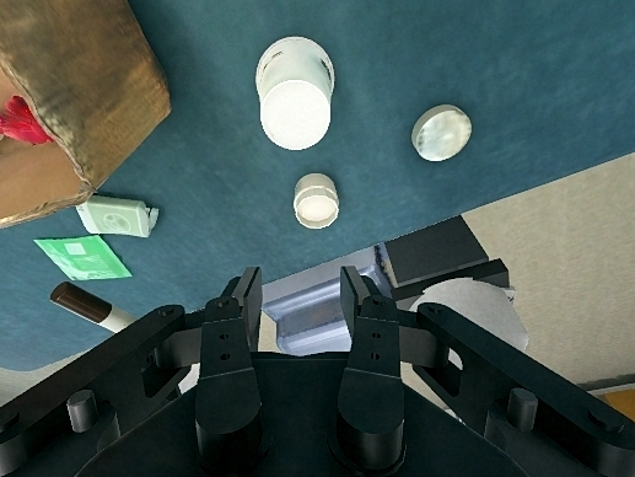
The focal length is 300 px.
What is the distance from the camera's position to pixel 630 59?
0.959 ft

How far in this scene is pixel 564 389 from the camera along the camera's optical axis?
7.4 cm

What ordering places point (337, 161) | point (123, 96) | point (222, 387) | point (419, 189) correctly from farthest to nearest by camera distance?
point (419, 189) → point (337, 161) → point (123, 96) → point (222, 387)

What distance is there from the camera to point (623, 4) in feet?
0.86

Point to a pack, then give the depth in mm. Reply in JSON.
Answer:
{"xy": [125, 213], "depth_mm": 345}

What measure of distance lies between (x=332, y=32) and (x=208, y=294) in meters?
0.41

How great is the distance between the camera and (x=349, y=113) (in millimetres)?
306

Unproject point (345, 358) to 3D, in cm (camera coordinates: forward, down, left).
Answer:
(8.5, 3.3, -0.7)

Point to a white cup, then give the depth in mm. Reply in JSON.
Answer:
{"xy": [286, 114], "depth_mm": 222}

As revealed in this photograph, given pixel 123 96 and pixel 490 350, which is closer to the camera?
pixel 490 350

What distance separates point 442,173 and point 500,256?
1.50m

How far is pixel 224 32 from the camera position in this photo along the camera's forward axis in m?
0.25

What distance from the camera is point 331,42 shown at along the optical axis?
26.1 centimetres

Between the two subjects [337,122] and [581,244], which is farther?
[581,244]

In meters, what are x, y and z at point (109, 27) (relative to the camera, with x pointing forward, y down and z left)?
(0.201, -0.151, 0.149)

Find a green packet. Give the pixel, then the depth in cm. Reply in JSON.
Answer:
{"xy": [64, 253], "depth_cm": 40.3}

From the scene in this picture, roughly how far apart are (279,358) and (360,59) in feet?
0.91

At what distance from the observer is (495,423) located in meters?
0.07

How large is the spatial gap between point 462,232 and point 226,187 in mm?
394

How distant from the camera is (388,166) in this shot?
35.2cm
